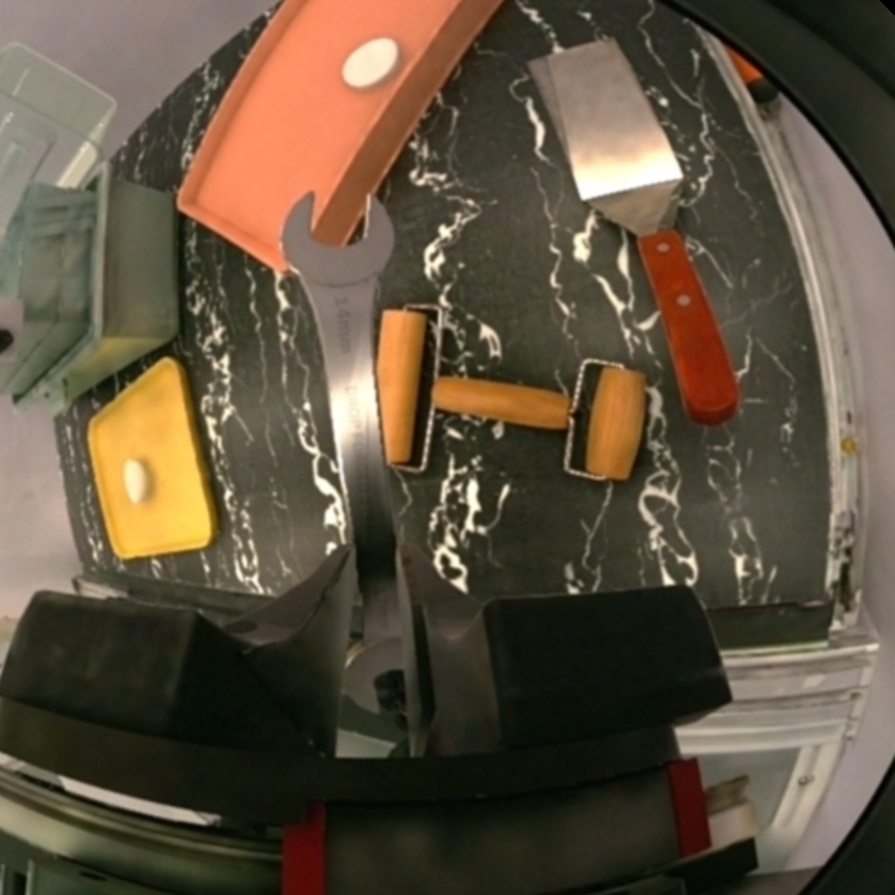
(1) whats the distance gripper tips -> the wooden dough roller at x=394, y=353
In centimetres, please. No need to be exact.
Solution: ~19 cm.
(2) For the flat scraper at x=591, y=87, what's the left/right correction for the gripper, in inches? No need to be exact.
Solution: Right by 6 in.
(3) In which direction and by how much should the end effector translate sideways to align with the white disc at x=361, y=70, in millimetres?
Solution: Left by 20 mm.
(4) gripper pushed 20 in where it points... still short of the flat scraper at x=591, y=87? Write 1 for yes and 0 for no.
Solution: 0
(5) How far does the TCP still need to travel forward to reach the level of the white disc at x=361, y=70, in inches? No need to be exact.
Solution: ~14 in.
